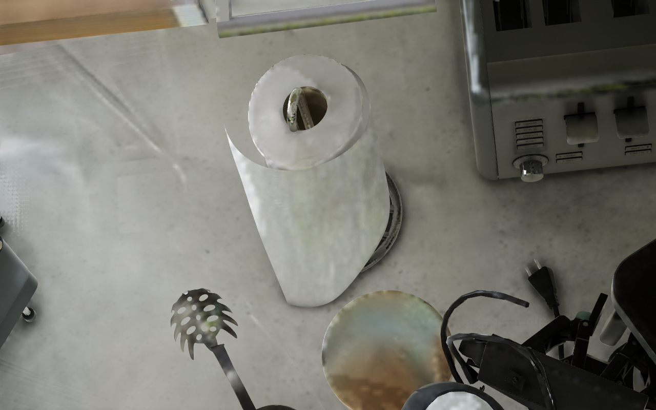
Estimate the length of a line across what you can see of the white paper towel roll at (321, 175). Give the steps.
Physical size ≈ 13.6 cm
Edges: (248, 200), (381, 156)
Apparent size = √((381 − 248)² + (200 − 156)²) = 140 px
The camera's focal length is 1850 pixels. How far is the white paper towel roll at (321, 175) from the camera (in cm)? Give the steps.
Distance = focal length × physical size / apparent size = 1850 × 13.6 / 140 = 179.7 cm
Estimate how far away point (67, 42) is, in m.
2.048
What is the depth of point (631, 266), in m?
1.531
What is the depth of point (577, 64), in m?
1.749
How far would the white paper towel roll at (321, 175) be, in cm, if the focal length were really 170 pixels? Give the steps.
Distance = focal length × physical size / apparent size = 170 × 13.6 / 140 = 16.5 cm
